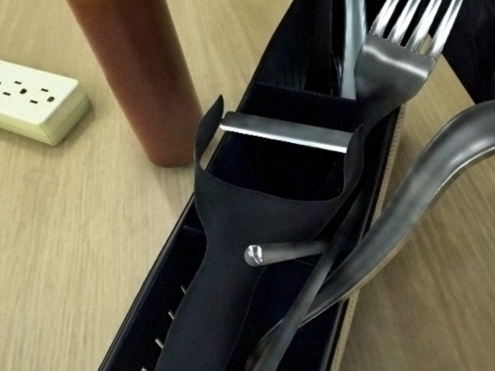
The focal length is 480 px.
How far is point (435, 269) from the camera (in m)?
0.255
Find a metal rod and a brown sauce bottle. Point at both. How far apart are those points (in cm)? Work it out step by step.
Metal rod: pixel (289, 252), depth ≈ 11.0 cm
Brown sauce bottle: pixel (134, 26), depth ≈ 24.0 cm
Gap in the image plane ≈ 10.9 cm
Depth gap = 24.0 - 11.0 = 13.0 cm
Total distance = √(gap in the image plane² + depth gap²) = √(10.9² + 13.0²) = 17.0 cm
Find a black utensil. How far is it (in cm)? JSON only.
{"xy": [222, 302], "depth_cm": 13.1}
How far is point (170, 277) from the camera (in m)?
0.163
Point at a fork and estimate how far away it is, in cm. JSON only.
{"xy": [379, 63], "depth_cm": 17.4}
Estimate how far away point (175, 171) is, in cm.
32.6
